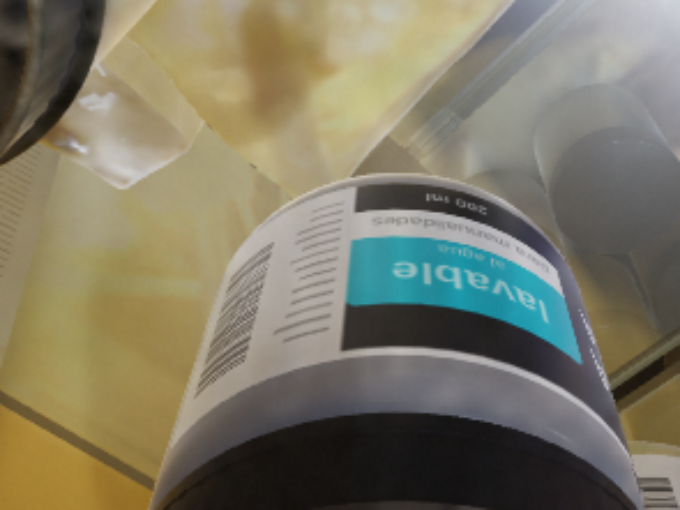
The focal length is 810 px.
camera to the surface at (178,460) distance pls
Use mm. 103 millimetres.
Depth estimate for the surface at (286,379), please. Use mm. 98 millimetres.
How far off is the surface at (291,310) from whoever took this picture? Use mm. 109 millimetres.
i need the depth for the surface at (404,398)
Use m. 0.093 metres.
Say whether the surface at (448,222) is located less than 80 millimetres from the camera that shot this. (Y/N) N.
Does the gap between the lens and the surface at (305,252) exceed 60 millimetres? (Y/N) Y.
